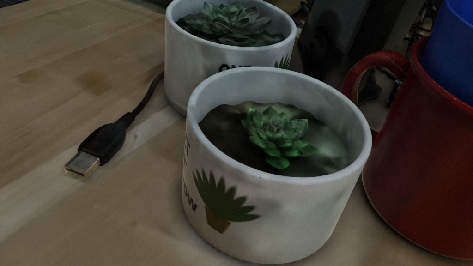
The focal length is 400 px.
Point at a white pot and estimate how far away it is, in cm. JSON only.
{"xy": [270, 182], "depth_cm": 14.2}
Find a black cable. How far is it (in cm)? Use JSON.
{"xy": [95, 149], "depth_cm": 20.6}
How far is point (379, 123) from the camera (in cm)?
27.7
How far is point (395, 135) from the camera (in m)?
0.189
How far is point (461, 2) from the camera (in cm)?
18.6
